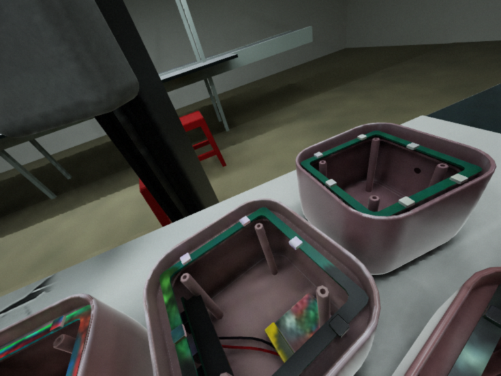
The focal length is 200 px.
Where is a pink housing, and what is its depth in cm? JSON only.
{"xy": [377, 206], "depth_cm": 10.6}
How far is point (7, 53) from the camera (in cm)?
18.7
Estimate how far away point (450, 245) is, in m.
0.13
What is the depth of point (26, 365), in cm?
11.1
